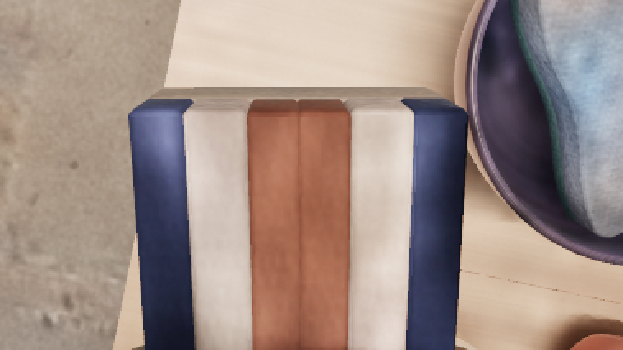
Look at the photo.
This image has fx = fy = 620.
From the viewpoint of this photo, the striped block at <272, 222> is 10.8cm away.
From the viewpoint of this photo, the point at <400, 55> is 30.8cm away.
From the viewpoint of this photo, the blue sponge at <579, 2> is 21.9cm away.
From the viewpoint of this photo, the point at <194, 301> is 11.1cm away.
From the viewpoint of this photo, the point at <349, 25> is 30.4cm away.
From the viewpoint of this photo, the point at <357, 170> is 10.6cm away.
